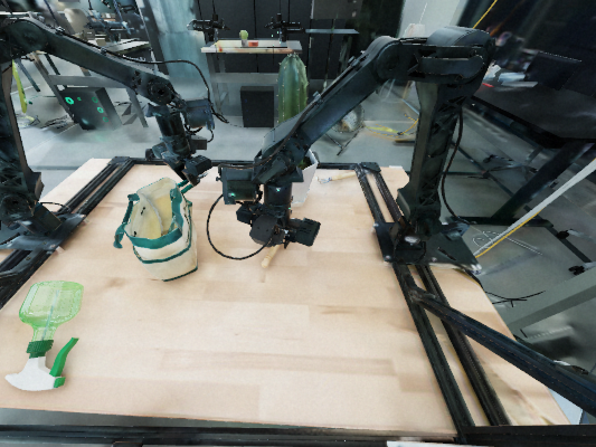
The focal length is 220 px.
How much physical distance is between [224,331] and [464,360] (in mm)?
438

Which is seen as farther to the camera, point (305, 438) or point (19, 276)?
point (19, 276)

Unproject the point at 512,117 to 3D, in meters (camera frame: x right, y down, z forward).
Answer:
(1.362, -0.682, 1.542)

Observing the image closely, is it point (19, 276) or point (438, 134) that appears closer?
point (438, 134)

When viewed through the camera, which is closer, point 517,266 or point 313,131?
point 313,131

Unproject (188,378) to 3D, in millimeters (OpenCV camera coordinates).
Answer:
(-190, 264, 350)

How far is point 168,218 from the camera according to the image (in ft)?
1.807

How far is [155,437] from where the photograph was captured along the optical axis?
30.2cm

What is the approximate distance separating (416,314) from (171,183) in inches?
24.32

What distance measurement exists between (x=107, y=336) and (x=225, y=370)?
0.239 metres

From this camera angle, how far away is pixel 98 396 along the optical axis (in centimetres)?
31.9

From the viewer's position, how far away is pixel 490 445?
0.968 ft

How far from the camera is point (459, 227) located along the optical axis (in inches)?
23.72

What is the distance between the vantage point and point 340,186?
30.01 inches

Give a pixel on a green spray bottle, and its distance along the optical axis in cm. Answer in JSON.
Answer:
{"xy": [35, 313], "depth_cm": 32.4}

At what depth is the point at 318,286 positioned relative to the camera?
0.492 m

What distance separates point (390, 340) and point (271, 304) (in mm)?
239

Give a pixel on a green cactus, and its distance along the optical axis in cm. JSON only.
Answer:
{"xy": [290, 92], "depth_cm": 46.7}

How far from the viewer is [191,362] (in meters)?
0.366
